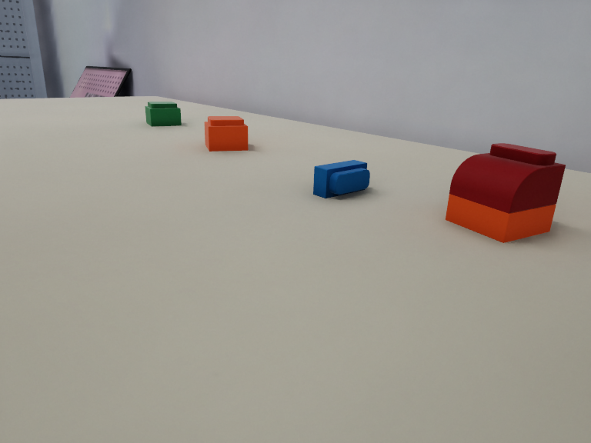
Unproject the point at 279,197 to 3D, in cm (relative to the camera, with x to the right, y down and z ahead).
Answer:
(-0.8, -1.3, 22.8)

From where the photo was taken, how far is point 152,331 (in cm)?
11.1

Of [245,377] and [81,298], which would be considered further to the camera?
[81,298]

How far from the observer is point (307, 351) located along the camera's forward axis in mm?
105

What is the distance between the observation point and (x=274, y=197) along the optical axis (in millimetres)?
227

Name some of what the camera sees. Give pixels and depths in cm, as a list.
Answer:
- small blue block [348, 183]: 22.8 cm
- green block [159, 111]: 45.8 cm
- red block [522, 201]: 17.3 cm
- orange block [228, 127]: 33.8 cm

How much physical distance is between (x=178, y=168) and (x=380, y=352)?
21.1 cm

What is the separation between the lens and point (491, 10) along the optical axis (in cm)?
34.5

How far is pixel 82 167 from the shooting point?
278 mm

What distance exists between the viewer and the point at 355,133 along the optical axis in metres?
0.455

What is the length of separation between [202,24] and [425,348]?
714mm

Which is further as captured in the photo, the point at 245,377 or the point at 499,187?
the point at 499,187

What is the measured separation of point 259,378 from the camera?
0.315 feet

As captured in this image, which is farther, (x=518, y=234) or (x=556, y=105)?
(x=556, y=105)

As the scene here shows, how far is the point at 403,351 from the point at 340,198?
0.424ft

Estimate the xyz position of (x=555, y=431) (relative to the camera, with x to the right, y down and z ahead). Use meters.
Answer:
(0.050, 0.040, 0.084)

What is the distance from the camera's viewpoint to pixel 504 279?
0.476 ft

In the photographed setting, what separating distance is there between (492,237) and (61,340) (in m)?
0.158
